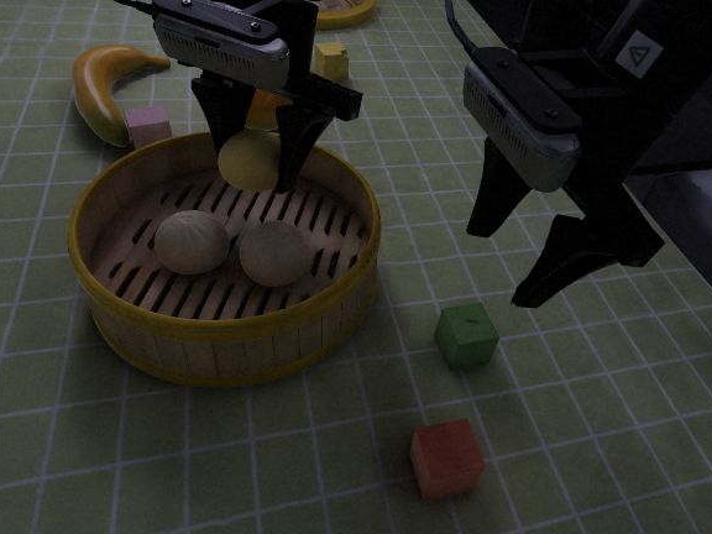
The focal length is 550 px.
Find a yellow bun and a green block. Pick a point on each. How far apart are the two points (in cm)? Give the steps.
Yellow bun: at (251, 148), depth: about 41.6 cm
Green block: at (470, 341), depth: about 39.8 cm
Offset across the image: about 21.8 cm
Depth offset = 41.6 - 39.8 = 1.8 cm
Straight-line distance = sqrt(offset across the image^2 + depth offset^2) = sqrt(21.8^2 + 1.8^2) = 21.9 cm
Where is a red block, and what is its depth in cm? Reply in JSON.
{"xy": [445, 474], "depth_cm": 32.5}
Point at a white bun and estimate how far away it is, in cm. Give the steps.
Pixel: (282, 251)
Opposite edges: (250, 278), (298, 229)
Span in pixels = sqrt((298 - 250)^2 + (278 - 229)^2) = 69 px
Actual span: about 5.0 cm
Depth = focal length * actual span / span in pixels = 550 * 5.0 / 69 = 39.9 cm
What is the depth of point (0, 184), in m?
0.484
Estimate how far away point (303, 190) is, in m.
0.496
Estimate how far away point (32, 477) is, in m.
0.322
